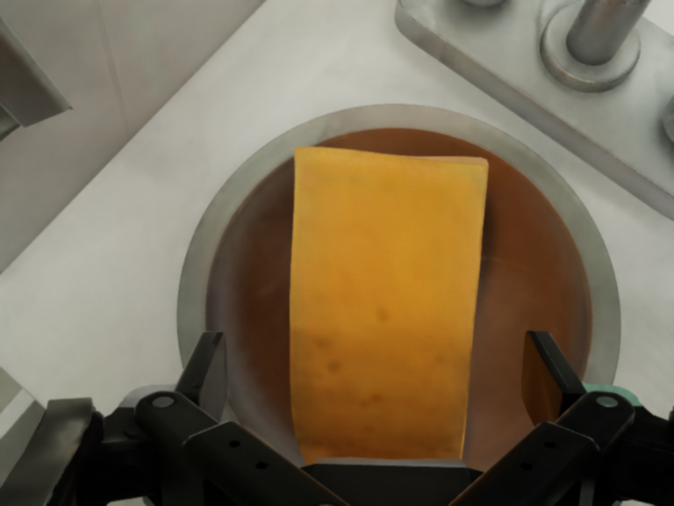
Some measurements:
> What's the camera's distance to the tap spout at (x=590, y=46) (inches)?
10.2 inches.
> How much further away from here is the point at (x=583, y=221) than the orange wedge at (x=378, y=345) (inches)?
2.6 inches.
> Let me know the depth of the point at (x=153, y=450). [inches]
6.2 inches.
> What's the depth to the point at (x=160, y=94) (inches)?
11.3 inches.
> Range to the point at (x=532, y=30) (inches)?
11.1 inches.
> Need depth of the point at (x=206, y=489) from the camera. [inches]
5.5 inches.
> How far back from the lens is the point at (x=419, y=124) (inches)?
11.2 inches.
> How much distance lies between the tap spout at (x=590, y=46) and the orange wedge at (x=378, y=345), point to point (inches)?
5.4 inches.
